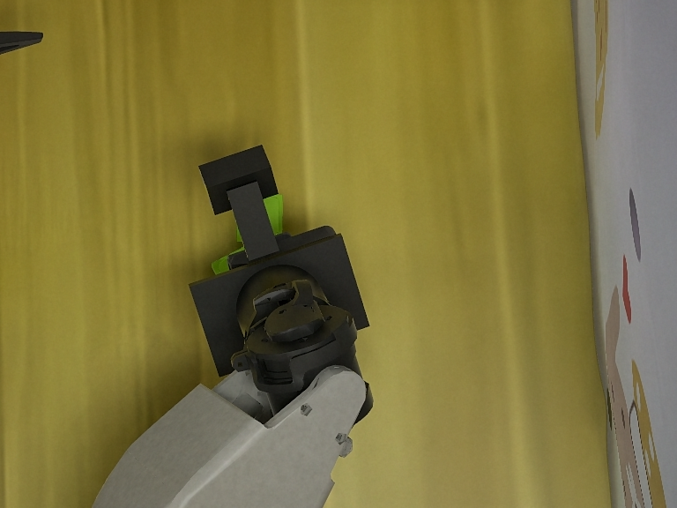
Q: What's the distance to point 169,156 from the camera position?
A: 1.67 metres
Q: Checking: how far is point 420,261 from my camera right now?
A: 1.67 metres
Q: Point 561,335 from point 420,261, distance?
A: 0.11 metres
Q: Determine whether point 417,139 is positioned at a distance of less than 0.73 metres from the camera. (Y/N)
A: N
